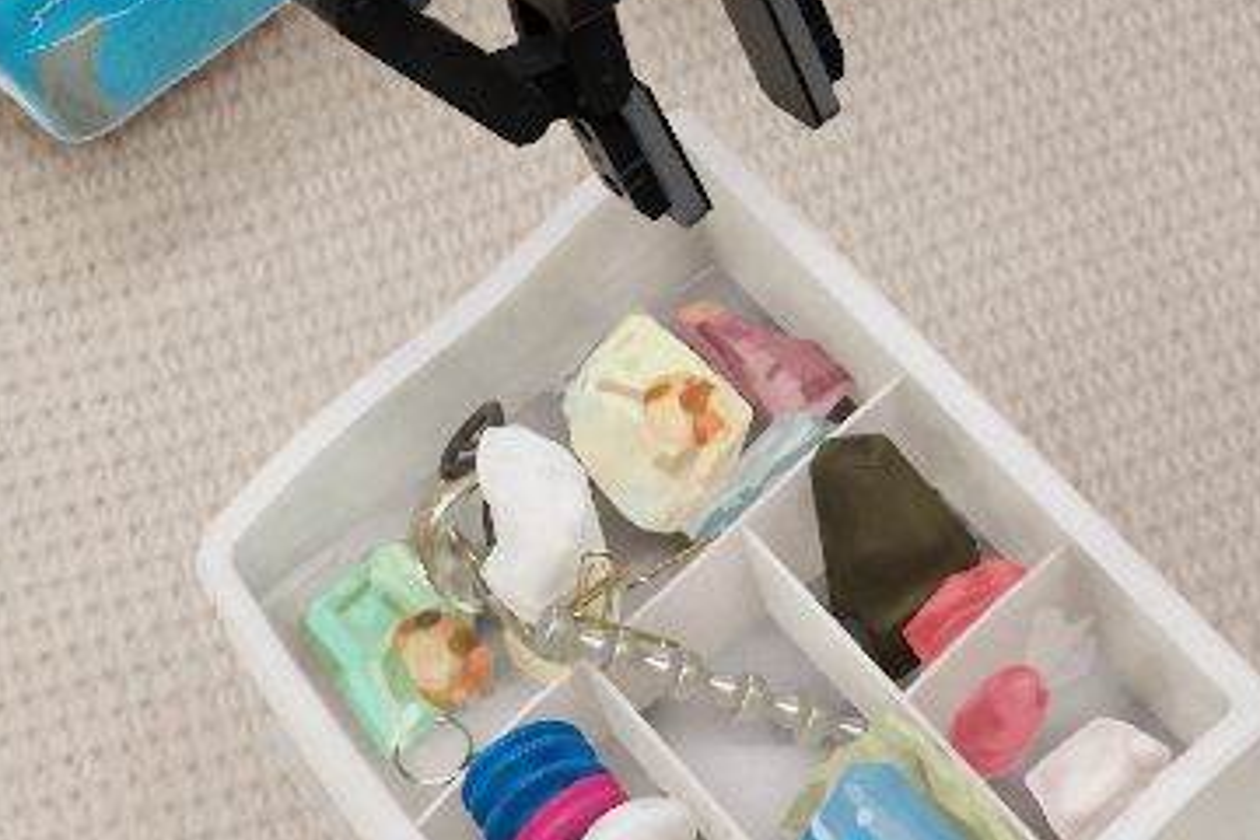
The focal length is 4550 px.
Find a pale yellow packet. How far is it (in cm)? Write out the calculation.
Pixel: (666, 449)
Edges: (595, 480), (703, 364)
Span in the image = √((703 - 595)² + (480 - 364)²) = 158 px
True span ≈ 3.6 cm
Depth = focal length × true span / span in the image = 4550 × 3.6 / 158 = 103.7 cm
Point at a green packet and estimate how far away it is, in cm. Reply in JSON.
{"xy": [358, 631], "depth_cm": 102.8}
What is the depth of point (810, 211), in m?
1.316
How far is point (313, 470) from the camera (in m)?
1.028
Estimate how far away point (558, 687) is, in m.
0.986
